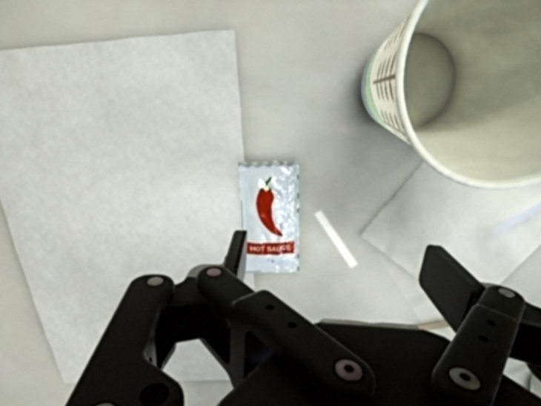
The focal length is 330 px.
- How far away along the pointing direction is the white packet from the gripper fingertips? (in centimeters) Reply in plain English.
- The axial distance from the jaws to the white packet is 7.6 centimetres.
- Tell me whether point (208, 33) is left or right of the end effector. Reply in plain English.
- In the photo, point (208, 33) is found to the left of the gripper.
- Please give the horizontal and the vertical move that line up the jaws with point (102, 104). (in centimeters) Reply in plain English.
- Lining up the fingers on point (102, 104) means moving them 14.9 centimetres left and 6.6 centimetres up.
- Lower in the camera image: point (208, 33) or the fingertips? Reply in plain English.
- In the camera image, the fingertips appear lower than point (208, 33).
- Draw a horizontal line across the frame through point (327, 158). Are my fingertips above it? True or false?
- False.
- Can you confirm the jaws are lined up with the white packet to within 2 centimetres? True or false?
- false
